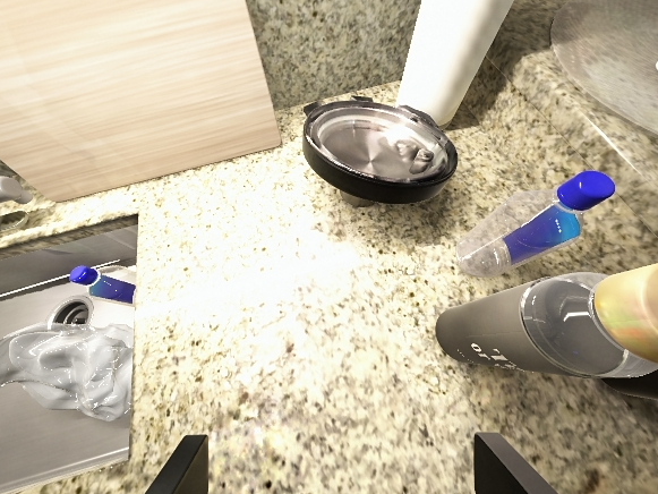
the point at <24, 298> distance to camera	0.530m
estimated depth of the water bottle at <109, 289>	0.395m
line length the water bottle at <109, 289> to the paper towel roll at <441, 30>	0.662m
the paper towel roll at <441, 30> camera depth	0.334m
camera range to the point at <627, 405>	0.297m
the point at <91, 34> depth value	0.302m
